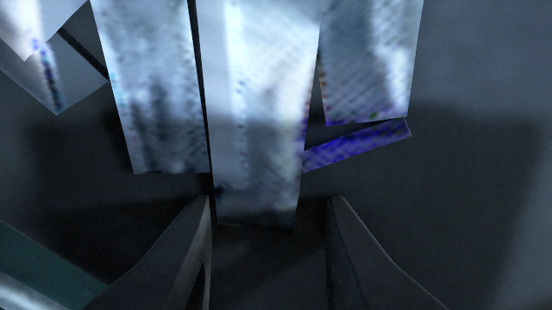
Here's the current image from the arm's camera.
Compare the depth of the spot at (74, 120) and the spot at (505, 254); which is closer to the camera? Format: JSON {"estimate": "spot at (74, 120)"}
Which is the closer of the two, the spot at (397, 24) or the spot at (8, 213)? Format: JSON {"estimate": "spot at (397, 24)"}
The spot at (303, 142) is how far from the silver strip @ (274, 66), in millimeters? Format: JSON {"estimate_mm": 18}
